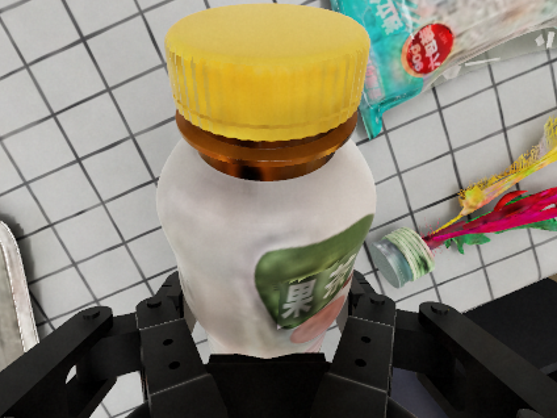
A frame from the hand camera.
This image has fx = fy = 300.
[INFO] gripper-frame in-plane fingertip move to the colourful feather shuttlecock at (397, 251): 10.2 cm right, 1.6 cm down
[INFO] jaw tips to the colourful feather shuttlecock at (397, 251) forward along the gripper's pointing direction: 8.1 cm
